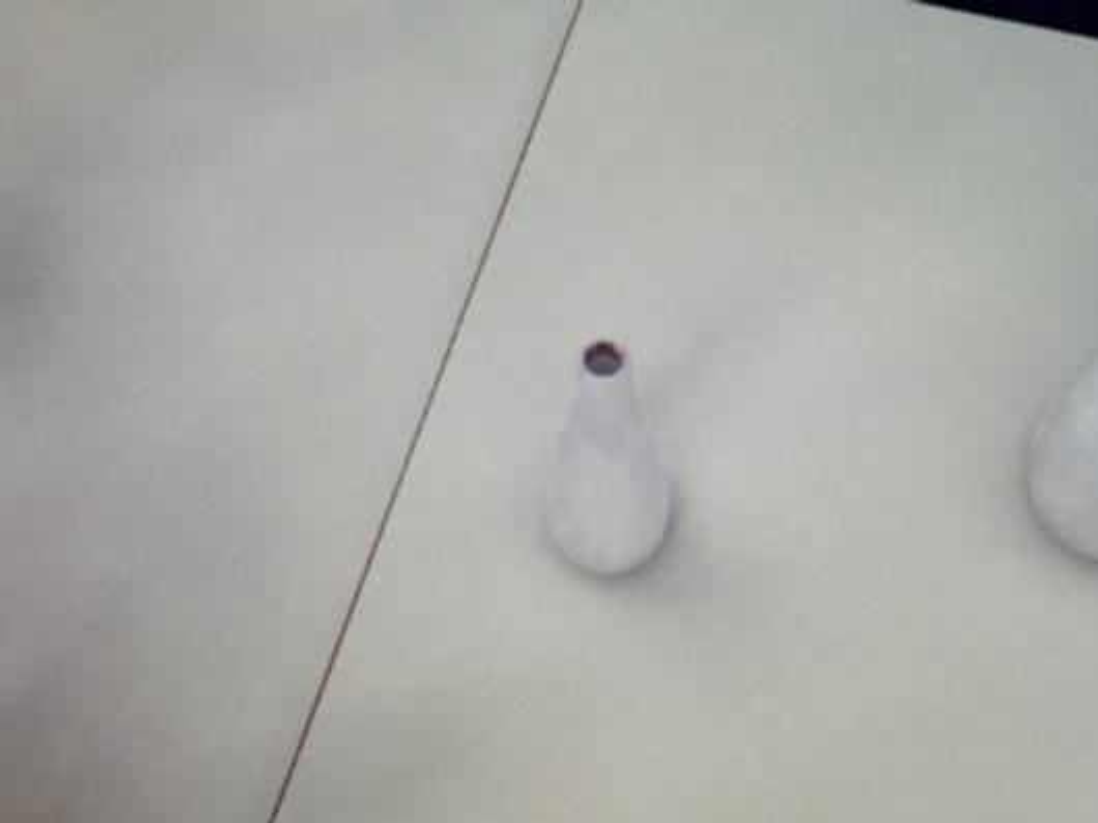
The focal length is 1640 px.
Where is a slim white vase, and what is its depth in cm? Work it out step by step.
Position in the image: (603, 533)
Edge pixels: (553, 456), (660, 456)
Size in pixels = 660 - 553 = 107 px
Real size ≈ 4.1 cm
Distance from the camera = focal length * real size / size in pixels = 1640 * 4.1 / 107 = 62.8 cm
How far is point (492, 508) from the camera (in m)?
0.685
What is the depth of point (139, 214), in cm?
76.0
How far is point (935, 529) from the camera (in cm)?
68.4
